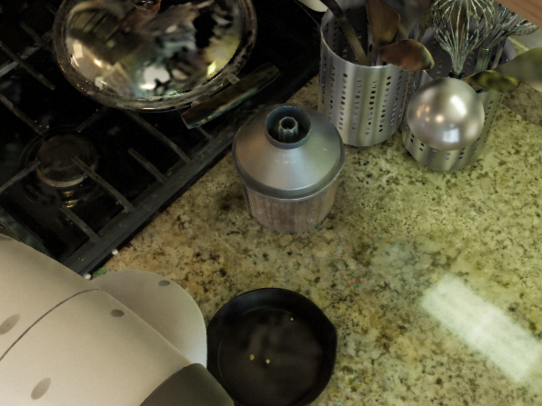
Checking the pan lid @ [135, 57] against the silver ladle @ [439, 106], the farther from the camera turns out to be the pan lid.
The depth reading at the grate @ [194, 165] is 43 inches.
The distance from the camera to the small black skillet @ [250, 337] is 39 inches.
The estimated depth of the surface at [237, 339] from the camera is 39 inches.
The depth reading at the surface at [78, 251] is 41 inches.
